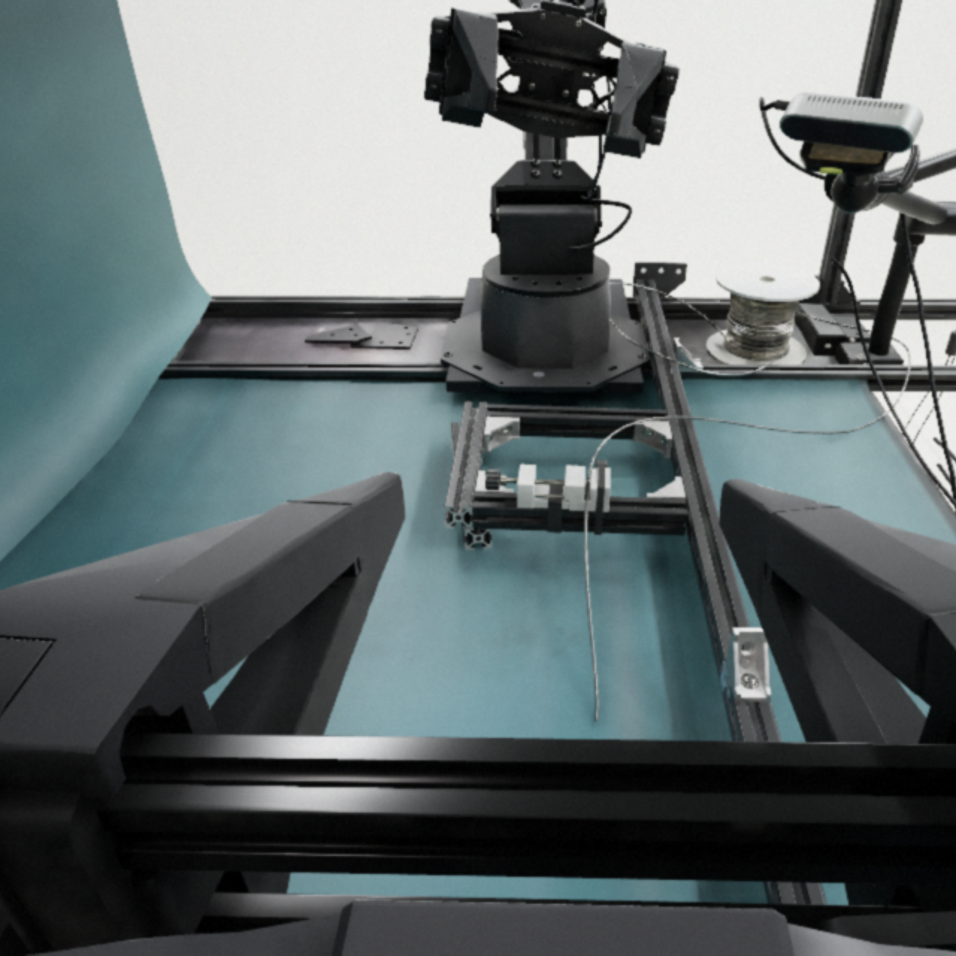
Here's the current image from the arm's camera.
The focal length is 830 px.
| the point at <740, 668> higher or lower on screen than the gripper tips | Lower |
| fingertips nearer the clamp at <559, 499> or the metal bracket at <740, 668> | The metal bracket |
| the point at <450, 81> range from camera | 49.2 centimeters |
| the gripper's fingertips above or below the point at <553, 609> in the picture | Above |
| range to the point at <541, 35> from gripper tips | 44.6 centimeters |
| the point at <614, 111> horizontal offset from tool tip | Right 2.6 centimeters |
